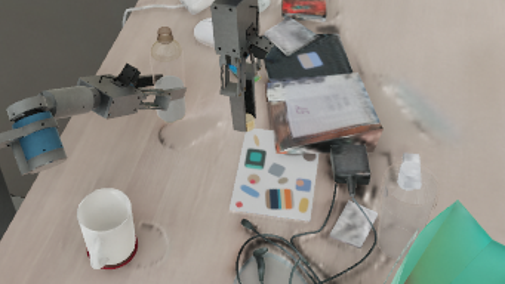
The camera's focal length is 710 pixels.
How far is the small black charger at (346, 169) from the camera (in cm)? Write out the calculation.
True size ≈ 7.0 cm
Edges: (333, 172), (369, 166)
Size in the image = sqrt((369 - 333)^2 + (172 - 166)^2) = 36 px
Depth = focal length * true size / size in the image = 710 * 7.0 / 36 = 138.1 cm
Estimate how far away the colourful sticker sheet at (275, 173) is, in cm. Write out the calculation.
True size ≈ 14.6 cm
Edges: (238, 168), (315, 179)
Size in the image = sqrt((315 - 238)^2 + (179 - 168)^2) = 78 px
Depth = focal length * true size / size in the image = 710 * 14.6 / 78 = 132.9 cm
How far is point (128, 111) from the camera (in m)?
1.216
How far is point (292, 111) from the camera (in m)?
1.430
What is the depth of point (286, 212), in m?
1.276
